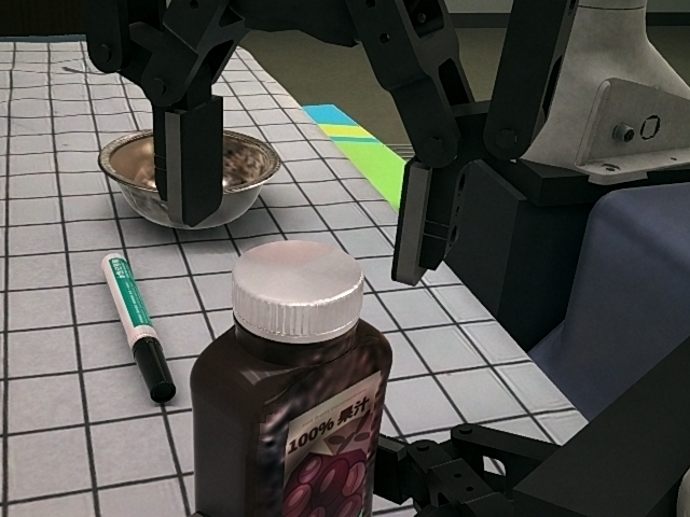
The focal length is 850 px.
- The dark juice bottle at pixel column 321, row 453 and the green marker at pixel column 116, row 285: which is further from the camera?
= green marker
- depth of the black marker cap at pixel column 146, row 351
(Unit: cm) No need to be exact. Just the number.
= 47
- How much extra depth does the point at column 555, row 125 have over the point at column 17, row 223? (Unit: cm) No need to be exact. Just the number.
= 11
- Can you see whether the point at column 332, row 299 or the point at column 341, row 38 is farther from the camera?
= point at column 332, row 299
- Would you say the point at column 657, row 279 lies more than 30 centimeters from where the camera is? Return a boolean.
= True
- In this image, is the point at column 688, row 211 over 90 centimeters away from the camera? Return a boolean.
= False
